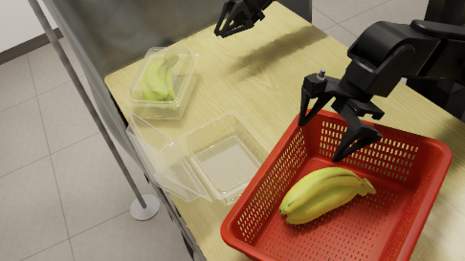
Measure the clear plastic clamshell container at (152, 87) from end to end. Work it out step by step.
True span ≈ 20.3 cm
Edges: (148, 118), (177, 46)
Span in pixels = sqrt((177 - 148)^2 + (118 - 46)^2) = 78 px
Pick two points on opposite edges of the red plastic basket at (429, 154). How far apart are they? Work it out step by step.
True span ≈ 26.9 cm
Edges: (260, 166), (419, 236)
Span in pixels = sqrt((419 - 260)^2 + (236 - 166)^2) = 174 px
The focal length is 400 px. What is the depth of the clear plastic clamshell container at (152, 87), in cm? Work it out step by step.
Distance = focal length * true span / span in pixels = 400 * 20.3 / 78 = 104.1 cm
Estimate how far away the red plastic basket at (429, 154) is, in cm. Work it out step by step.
Distance = focal length * true span / span in pixels = 400 * 26.9 / 174 = 61.8 cm
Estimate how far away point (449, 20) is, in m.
0.99
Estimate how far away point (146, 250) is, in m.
1.68
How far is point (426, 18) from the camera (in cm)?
101.2
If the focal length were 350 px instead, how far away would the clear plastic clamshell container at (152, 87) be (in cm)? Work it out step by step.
Distance = focal length * true span / span in pixels = 350 * 20.3 / 78 = 91.1 cm
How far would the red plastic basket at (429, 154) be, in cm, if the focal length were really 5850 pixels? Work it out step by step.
Distance = focal length * true span / span in pixels = 5850 * 26.9 / 174 = 904.4 cm
